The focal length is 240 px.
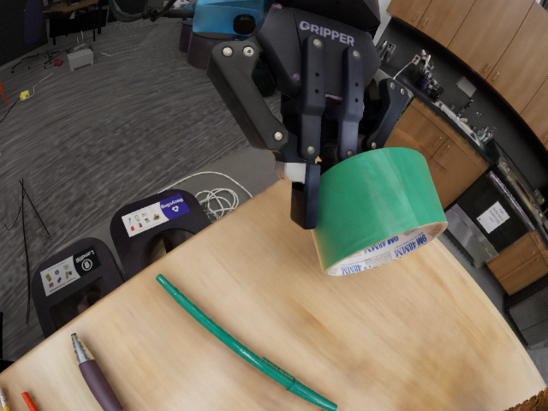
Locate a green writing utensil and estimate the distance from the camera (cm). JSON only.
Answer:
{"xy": [182, 300], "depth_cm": 13.9}

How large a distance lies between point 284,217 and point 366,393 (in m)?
0.167

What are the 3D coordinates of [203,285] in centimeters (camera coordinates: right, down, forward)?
(-4.9, 5.6, 15.7)

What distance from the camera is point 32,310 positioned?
0.673m

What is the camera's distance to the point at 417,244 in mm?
149

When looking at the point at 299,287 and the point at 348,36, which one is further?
the point at 299,287

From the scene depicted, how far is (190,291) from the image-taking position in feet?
0.497

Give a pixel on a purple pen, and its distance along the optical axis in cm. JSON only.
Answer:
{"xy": [95, 382], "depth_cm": 8.3}

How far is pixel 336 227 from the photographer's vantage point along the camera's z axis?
0.387 feet

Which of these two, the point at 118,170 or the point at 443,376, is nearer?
the point at 443,376

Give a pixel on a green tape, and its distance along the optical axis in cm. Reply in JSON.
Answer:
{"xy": [358, 216], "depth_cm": 11.0}

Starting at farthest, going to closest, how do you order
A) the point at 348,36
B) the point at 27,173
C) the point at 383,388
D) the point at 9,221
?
1. the point at 27,173
2. the point at 9,221
3. the point at 383,388
4. the point at 348,36

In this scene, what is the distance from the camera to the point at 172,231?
0.877 m

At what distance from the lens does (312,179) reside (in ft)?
0.413

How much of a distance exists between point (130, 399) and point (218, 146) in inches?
68.41

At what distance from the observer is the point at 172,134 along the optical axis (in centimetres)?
165.1

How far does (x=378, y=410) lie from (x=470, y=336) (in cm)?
16.6

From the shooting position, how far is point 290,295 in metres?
0.172

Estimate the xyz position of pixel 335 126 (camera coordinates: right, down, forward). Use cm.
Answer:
(3.9, -5.1, 14.5)

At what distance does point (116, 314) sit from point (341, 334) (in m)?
0.163
